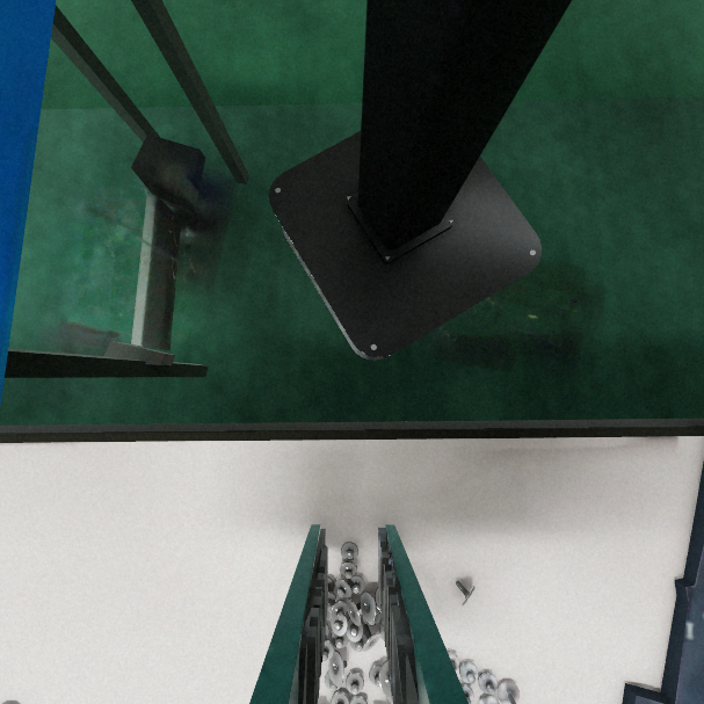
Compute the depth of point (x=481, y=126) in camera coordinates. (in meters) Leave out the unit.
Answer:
0.304
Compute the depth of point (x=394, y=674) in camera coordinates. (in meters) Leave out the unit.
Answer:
0.064
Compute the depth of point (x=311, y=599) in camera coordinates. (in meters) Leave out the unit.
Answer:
0.072
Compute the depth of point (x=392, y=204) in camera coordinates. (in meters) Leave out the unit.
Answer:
0.403
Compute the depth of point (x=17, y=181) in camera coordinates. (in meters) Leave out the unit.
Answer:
0.181
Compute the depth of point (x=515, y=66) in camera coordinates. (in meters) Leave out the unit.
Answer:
0.245
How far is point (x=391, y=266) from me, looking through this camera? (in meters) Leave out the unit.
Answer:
0.531
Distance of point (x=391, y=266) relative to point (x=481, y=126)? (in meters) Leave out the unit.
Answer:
0.257
